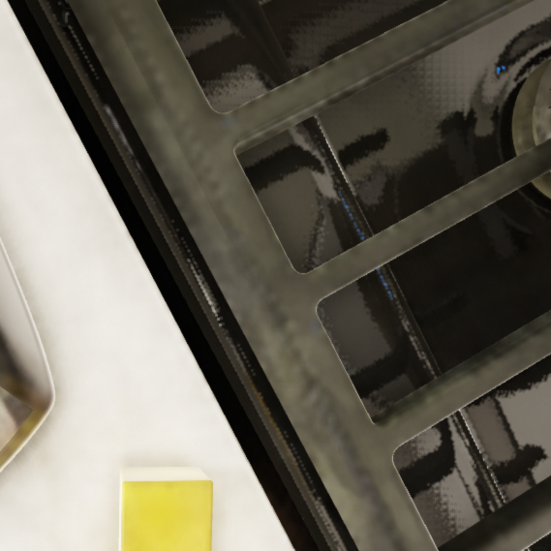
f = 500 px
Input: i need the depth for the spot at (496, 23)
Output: 11.1 inches
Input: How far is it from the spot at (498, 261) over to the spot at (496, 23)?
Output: 4.1 inches
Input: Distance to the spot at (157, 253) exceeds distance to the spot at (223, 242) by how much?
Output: 2.6 inches
